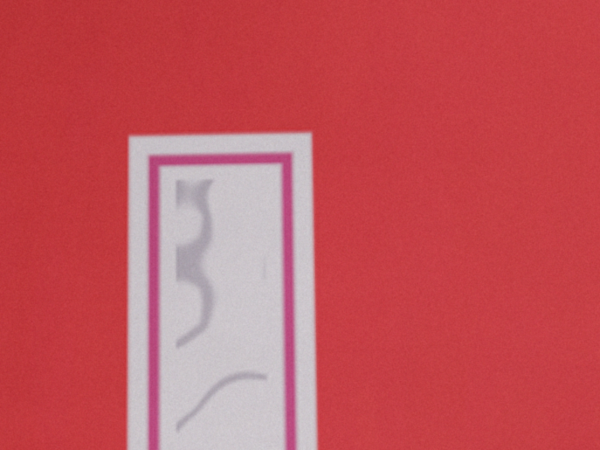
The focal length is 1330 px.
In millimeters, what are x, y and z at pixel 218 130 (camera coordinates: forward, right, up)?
(113, -7, 8)

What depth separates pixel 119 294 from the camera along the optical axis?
111 mm

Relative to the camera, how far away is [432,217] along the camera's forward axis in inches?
4.38

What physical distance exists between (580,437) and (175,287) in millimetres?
35

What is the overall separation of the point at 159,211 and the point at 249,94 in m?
0.01

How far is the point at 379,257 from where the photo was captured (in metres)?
0.11

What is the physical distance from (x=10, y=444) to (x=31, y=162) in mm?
23

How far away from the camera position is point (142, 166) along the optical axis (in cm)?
11.2

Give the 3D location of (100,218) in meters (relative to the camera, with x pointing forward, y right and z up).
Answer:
(0.112, -0.017, 0.001)

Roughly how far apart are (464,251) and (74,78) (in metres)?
0.04

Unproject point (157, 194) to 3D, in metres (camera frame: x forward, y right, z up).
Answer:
(0.112, -0.012, 0.003)

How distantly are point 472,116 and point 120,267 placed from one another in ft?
0.11

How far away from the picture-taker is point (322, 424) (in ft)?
0.36

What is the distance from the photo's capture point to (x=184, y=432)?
11.0cm

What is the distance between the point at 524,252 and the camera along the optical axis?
0.363ft

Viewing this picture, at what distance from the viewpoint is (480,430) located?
10.9 cm

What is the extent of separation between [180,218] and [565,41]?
0.04 meters

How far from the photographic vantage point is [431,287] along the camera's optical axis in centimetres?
11.1
